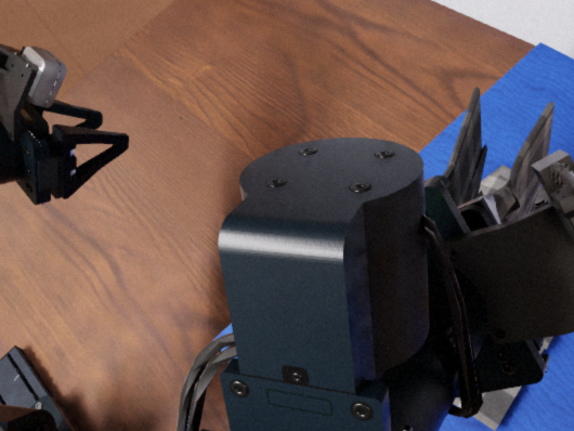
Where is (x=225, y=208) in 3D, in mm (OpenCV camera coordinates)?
(-83, -10, 913)

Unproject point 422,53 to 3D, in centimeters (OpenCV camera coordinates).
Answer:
(19.3, -23.0, 94.3)

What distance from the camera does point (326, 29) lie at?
1.029 m

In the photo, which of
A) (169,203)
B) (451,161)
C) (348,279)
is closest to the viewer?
(348,279)

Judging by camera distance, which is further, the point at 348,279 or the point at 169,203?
the point at 169,203

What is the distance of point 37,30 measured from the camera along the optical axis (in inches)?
41.45

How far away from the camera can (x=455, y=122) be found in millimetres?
732

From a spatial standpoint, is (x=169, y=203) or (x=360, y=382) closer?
(x=360, y=382)

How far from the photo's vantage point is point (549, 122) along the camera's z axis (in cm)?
44.9

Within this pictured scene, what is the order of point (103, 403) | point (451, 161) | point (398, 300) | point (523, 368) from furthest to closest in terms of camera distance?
point (103, 403) → point (451, 161) → point (523, 368) → point (398, 300)

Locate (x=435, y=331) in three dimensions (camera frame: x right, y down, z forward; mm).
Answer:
(56, 44, 254)

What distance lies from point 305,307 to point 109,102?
0.990 metres

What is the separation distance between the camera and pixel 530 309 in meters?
0.276

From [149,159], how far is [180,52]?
0.216 metres

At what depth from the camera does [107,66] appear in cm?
114.9

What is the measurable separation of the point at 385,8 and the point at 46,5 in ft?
1.716

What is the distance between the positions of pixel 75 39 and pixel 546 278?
3.276 ft

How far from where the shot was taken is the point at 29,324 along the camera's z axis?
3.008 feet

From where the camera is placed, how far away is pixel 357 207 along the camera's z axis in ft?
0.586

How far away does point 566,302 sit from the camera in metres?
0.270

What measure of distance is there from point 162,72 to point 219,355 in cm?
94.2

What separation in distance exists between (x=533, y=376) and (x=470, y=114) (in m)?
0.226

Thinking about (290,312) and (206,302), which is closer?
(290,312)
